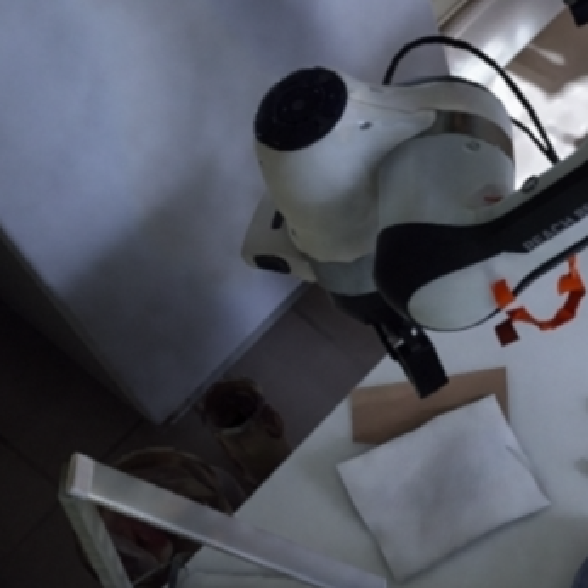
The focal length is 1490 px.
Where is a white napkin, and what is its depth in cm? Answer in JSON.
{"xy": [463, 490], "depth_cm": 148.2}
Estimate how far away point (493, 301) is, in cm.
100.2
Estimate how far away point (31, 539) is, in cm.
242.3
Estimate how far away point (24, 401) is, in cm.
254.6
